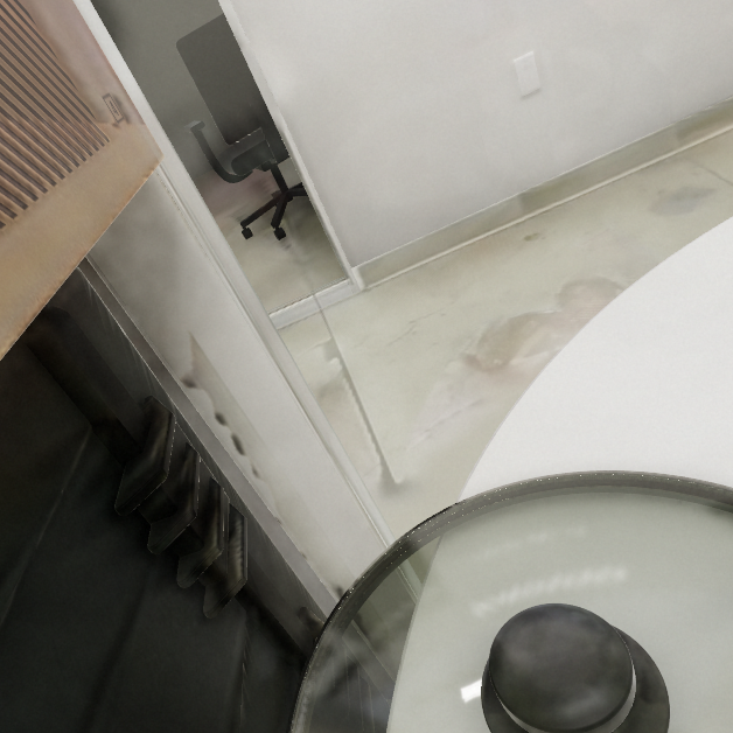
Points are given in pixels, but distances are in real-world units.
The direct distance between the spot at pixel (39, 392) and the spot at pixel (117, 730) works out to 7.1 in.
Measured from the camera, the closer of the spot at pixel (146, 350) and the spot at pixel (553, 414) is the spot at pixel (553, 414).
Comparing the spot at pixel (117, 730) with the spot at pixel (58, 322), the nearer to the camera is the spot at pixel (117, 730).
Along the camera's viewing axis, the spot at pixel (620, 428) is 13.2 in out.
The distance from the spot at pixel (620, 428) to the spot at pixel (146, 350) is 15.9 in.
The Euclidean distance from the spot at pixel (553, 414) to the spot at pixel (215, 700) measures 11.0 in.
